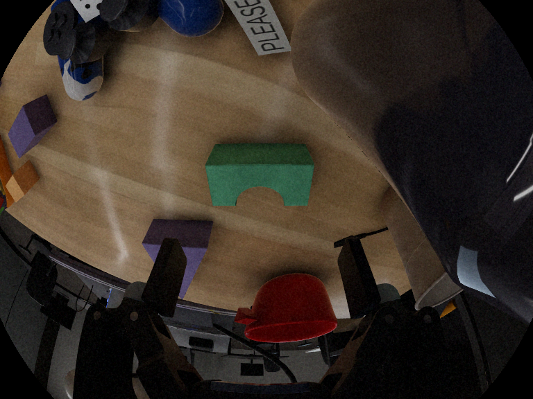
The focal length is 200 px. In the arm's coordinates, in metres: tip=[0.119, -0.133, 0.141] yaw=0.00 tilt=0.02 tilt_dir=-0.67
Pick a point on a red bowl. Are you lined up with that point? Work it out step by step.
Red bowl: pixel (298, 304)
Going straight down, the gripper lands at: (261, 163)
Error right in the image ≈ 0.044 m
Error up in the image ≈ -0.163 m
Image right, in the arm's axes = (cos(yaw), sin(yaw)) = (cos(0.00), sin(0.00)) = (1.000, 0.000)
Image up, in the arm's axes = (-sin(yaw), cos(yaw)) = (0.000, 1.000)
Move = error right × image right + error up × image up = 0.044 × (1.000, 0.000) + (-0.163) × (0.000, 1.000) = (0.044, -0.163) m
New position = tip + move = (0.119, -0.133) + (0.044, -0.163) = (0.163, -0.296) m
Length of the move = √(0.044² + (-0.163)²) = 0.169 m
Lined up (within 0.02 m)? 0.169 ≥ 0.02, so no
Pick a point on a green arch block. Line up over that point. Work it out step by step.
Green arch block: pixel (251, 170)
Going straight down, the gripper lands at: (261, 163)
Error right in the image ≈ -0.006 m
Error up in the image ≈ 0.015 m, after correcting for the viewing angle (in raw pixels, the point is below the landing spot)
Image right, in the arm's axes = (cos(yaw), sin(yaw)) = (cos(0.00), sin(0.00)) = (1.000, 0.000)
Image up, in the arm's axes = (-sin(yaw), cos(yaw)) = (0.000, 1.000)
Move = error right × image right + error up × image up = -0.006 × (1.000, 0.000) + 0.015 × (0.000, 1.000) = (-0.006, 0.015) m
New position = tip + move = (0.119, -0.133) + (-0.006, 0.015) = (0.113, -0.118) m
Length of the move = √((-0.006)² + 0.015²) = 0.016 m
Lined up before moving (within 0.02 m)? 0.016 < 0.02, so yes
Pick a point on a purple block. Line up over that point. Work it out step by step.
Purple block: pixel (53, 121)
Going straight down, the gripper lands at: (261, 163)
Error right in the image ≈ -0.220 m
Error up in the image ≈ 0.076 m
Image right, in the arm's axes = (cos(yaw), sin(yaw)) = (cos(0.00), sin(0.00)) = (1.000, 0.000)
Image up, in the arm's axes = (-sin(yaw), cos(yaw)) = (0.000, 1.000)
Move = error right × image right + error up × image up = -0.220 × (1.000, 0.000) + 0.076 × (0.000, 1.000) = (-0.220, 0.076) m
New position = tip + move = (0.119, -0.133) + (-0.220, 0.076) = (-0.101, -0.057) m
Length of the move = √((-0.220)² + 0.076²) = 0.233 m
Lined up before moving (within 0.02 m)? 0.233 ≥ 0.02, so no
